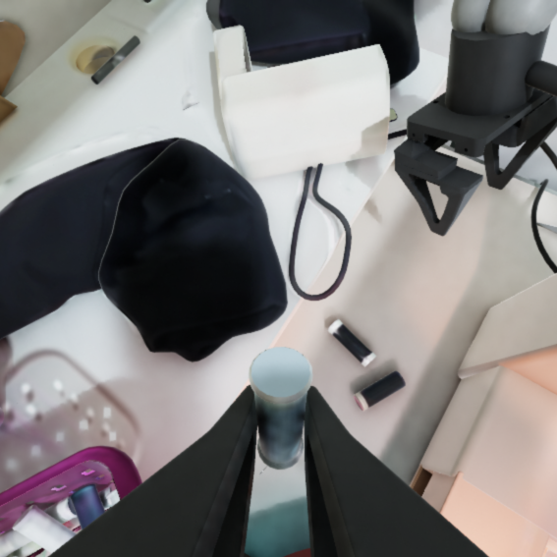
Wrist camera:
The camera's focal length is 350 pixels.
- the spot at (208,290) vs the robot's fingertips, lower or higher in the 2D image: Higher
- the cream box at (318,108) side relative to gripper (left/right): Right
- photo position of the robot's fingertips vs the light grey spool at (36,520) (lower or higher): Higher
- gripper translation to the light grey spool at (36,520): Left by 16.3 centimetres, down by 15.0 centimetres, forward by 4.9 centimetres
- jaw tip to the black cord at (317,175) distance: 31.0 centimetres
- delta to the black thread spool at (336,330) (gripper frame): Right by 5.5 centimetres, down by 12.3 centimetres, forward by 24.7 centimetres
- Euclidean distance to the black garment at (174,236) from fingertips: 23.4 centimetres
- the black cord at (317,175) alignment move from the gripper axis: Right by 3.2 centimetres, up by 3.0 centimetres
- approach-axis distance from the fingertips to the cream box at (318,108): 29.9 centimetres
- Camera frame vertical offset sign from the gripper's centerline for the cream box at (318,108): Up
